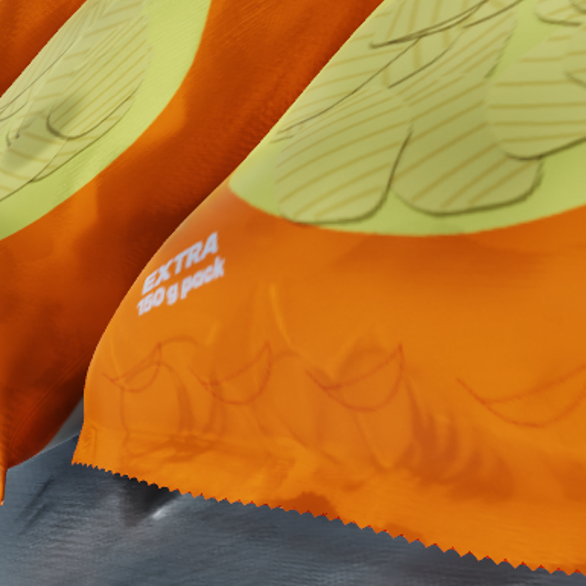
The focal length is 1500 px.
- Work out how far the point at (32, 299) is from the camera's viewpoint. I need it in mm.
- Around 363 mm
- Is the point at (274, 364) at less than 400 mm from the camera? Yes or no?
- Yes
- Checking: how far is the point at (34, 148) from my camera right now in mm?
- Around 402 mm
